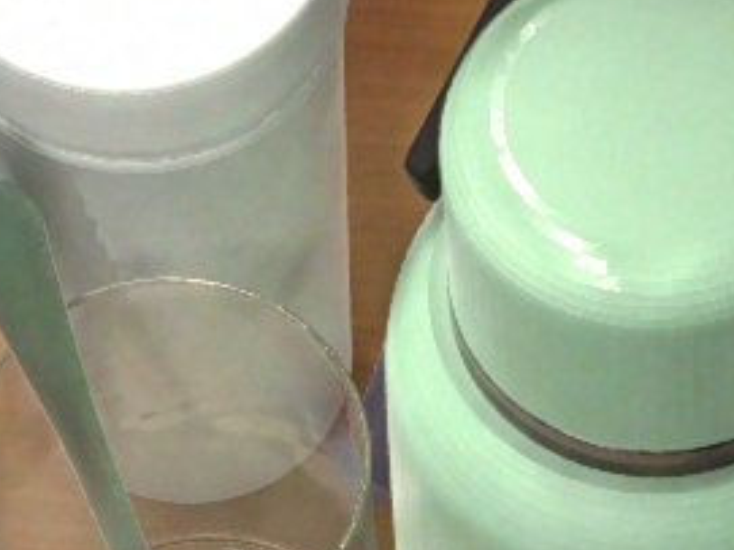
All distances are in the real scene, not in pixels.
What distance separates pixel (540, 429) from pixel (502, 277)? Roughly is fine. Tell me briefly.
Answer:
Approximately 4 centimetres.
Tell me the distance from the viewpoint to pixel (291, 85). Roughly is fine. Tell me briefly.
Answer:
Looks like 74 centimetres.
So how far away from us is pixel (101, 453) in this picture? Roughly is fine. Answer in a sentence.
Answer:
It's 78 centimetres away.
